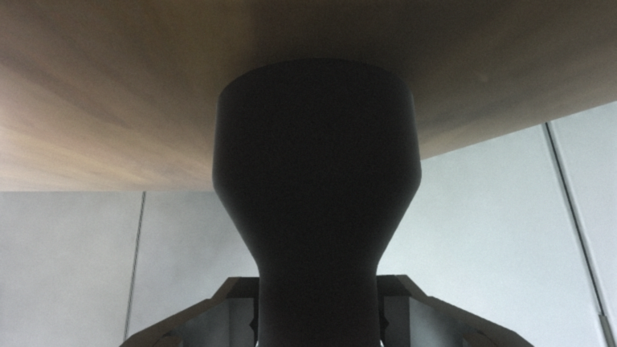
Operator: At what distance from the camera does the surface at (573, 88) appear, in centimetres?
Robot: 9 cm
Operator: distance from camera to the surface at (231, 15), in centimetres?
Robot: 5 cm
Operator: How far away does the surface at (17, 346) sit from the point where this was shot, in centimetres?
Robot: 30 cm
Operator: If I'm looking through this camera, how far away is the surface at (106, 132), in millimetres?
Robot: 122 mm
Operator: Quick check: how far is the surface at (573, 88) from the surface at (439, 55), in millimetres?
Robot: 82 mm
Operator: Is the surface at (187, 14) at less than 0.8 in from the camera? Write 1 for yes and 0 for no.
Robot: 0
